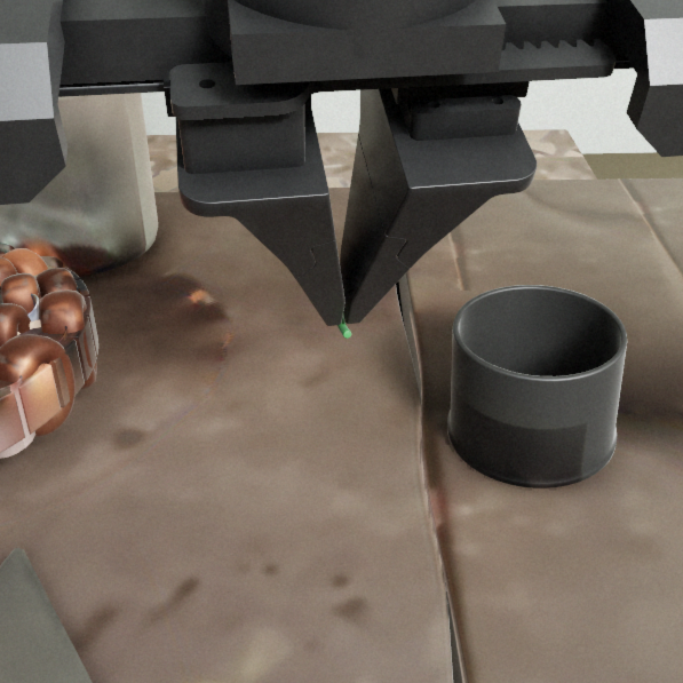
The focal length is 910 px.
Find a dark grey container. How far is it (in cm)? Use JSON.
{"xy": [515, 384], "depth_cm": 28.1}
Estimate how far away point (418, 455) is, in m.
0.32
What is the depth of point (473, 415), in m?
0.30
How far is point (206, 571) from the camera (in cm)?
27.0
